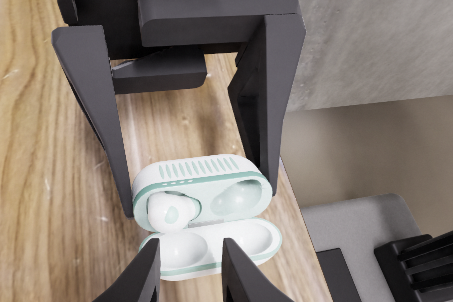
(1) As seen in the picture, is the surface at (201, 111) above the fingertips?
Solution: Yes
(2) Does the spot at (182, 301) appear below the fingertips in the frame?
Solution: Yes
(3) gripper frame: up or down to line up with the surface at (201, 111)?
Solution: down
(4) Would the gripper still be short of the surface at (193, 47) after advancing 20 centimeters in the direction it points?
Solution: No
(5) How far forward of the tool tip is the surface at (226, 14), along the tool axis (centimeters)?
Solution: 6.6
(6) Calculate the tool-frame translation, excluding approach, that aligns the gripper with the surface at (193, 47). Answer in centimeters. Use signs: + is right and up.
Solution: (0.2, 4.8)
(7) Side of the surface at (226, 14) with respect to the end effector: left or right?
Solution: right
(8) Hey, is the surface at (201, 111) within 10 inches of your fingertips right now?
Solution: Yes
